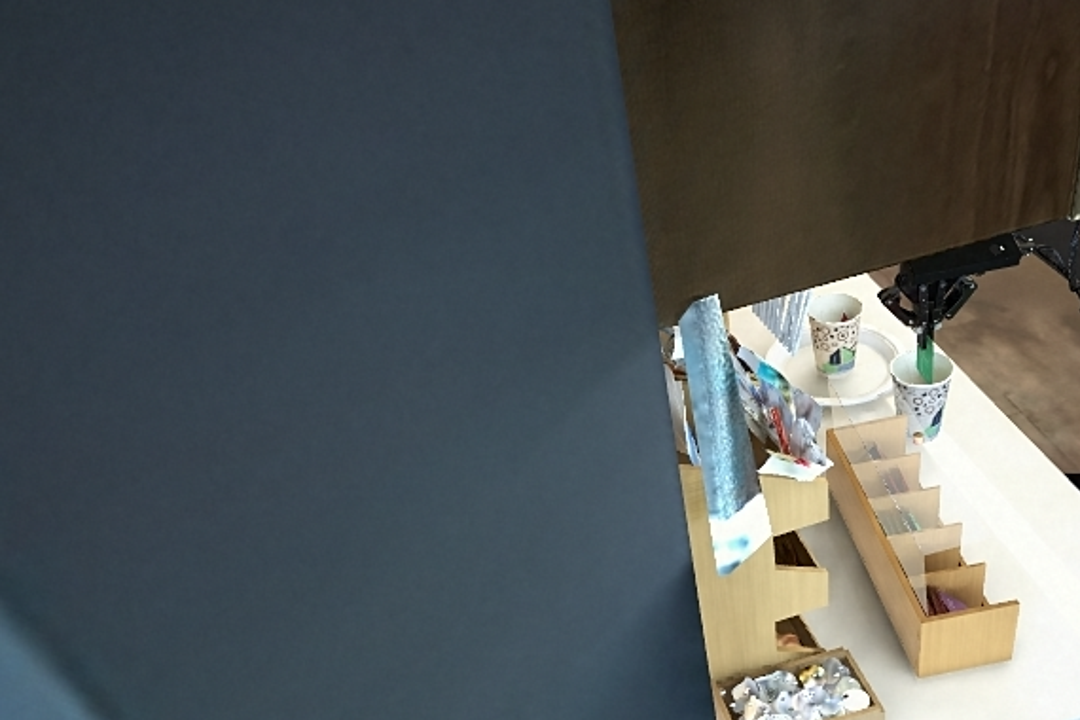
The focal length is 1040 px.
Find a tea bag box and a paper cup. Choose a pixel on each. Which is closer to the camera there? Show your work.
Tea bag box: pixel (900, 455), depth ≈ 120.0 cm
Paper cup: pixel (830, 336), depth ≈ 159.2 cm
Comparison: 120.0 < 159.2
Closer to the camera: tea bag box
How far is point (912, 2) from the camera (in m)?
0.638
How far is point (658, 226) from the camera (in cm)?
68.3
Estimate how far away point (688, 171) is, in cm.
66.6
